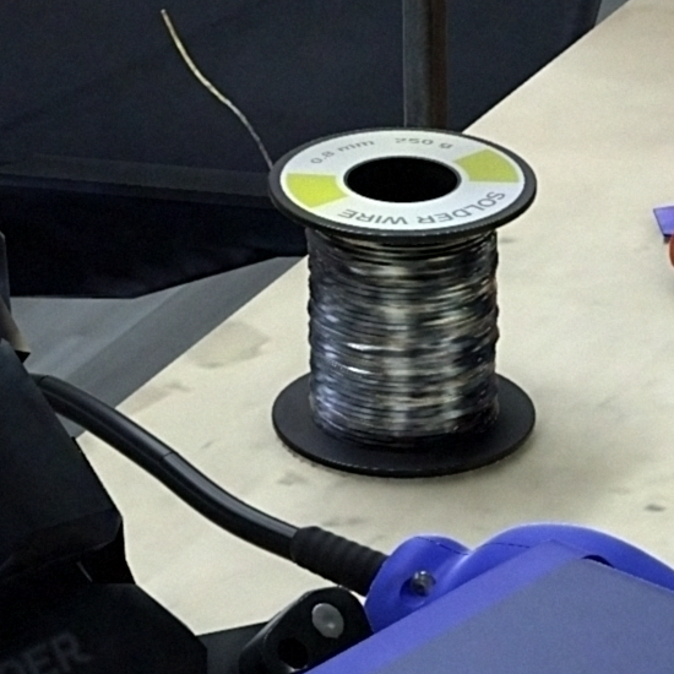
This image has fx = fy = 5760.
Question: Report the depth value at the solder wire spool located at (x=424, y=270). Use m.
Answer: 1.17

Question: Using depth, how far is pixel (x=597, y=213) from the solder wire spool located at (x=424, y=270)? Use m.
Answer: 0.14

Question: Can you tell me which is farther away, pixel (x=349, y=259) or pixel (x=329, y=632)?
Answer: pixel (x=349, y=259)

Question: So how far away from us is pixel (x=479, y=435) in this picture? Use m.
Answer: 1.19

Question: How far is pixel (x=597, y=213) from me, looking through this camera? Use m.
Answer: 1.30

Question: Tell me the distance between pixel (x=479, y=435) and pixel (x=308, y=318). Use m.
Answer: 0.07

